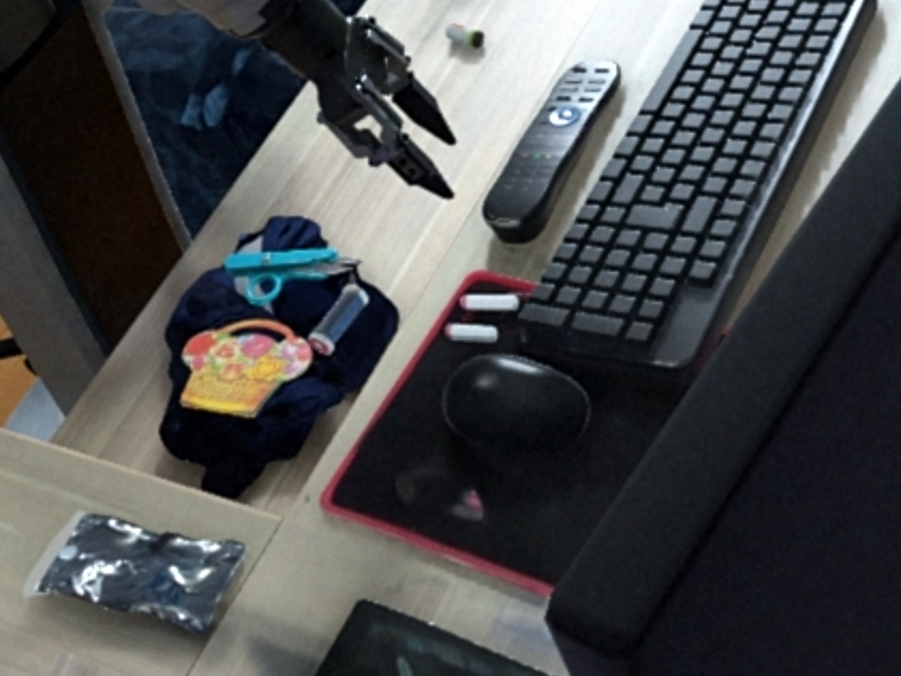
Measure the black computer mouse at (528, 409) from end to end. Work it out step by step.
Physical size ≈ 9.1 cm
Edges: (447, 383), (584, 428)
Apparent size = √((584 − 447)² + (428 − 383)²) = 144 px
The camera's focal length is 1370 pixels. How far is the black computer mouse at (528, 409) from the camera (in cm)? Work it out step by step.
Depth = focal length × physical size / apparent size = 1370 × 9.1 / 144 = 86.6 cm
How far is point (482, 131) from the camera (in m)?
1.213
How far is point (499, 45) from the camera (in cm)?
129.3
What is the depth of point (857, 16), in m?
0.992
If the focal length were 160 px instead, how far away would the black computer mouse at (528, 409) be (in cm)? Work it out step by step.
Depth = focal length × physical size / apparent size = 160 × 9.1 / 144 = 10.1 cm
